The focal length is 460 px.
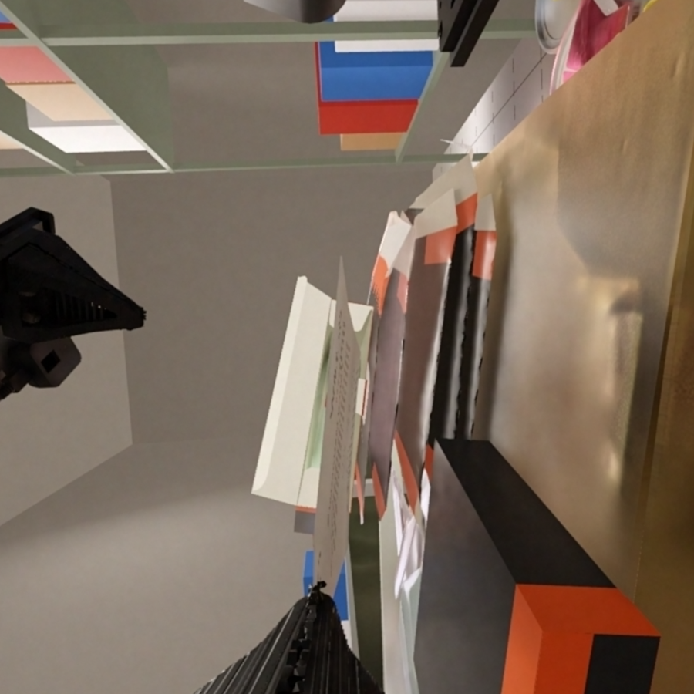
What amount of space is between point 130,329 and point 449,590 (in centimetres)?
27.3

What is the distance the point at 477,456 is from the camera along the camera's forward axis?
0.294 meters

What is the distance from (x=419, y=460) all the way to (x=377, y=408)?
0.395 ft

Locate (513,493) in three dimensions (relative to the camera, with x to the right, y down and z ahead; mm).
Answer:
(90, 79, 243)

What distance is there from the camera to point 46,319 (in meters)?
0.319

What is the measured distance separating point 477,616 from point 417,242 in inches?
12.64

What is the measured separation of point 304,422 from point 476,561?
0.559 ft

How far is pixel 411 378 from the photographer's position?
15.95 inches

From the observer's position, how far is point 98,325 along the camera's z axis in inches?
12.77

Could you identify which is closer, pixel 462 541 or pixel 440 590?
pixel 462 541

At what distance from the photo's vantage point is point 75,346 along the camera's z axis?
38.9 cm

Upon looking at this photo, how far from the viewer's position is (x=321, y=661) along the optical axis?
0.076 meters

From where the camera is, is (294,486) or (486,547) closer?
(486,547)

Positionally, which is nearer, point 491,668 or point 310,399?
point 491,668

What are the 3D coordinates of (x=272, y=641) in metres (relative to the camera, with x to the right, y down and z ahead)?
(-0.014, 0.054, 0.084)

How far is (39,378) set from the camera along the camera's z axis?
35.8cm

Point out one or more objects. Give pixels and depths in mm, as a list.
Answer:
- black box (534, 619): 152 mm
- white printed leaflet (324, 555): 138 mm

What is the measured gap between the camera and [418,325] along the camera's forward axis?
0.399 metres
